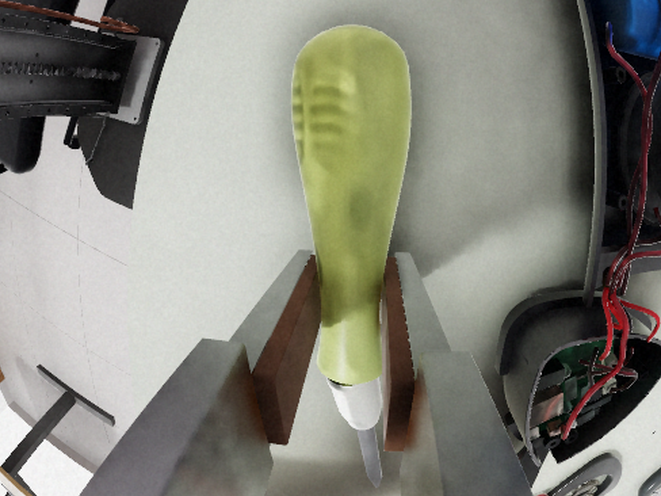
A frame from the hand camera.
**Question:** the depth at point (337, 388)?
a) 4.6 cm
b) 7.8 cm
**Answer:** b

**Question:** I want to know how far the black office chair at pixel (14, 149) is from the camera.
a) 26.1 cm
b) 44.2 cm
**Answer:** b

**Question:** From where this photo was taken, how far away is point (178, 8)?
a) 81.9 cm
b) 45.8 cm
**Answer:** b

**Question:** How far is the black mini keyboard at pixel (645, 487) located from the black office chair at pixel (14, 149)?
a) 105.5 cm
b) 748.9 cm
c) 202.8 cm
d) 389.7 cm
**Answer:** a

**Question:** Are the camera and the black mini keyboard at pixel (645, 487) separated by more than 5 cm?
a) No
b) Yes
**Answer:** b

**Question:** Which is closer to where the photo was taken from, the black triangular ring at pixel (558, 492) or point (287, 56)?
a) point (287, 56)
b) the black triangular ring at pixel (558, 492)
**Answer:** a

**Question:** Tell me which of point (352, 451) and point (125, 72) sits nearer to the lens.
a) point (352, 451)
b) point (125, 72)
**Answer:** a

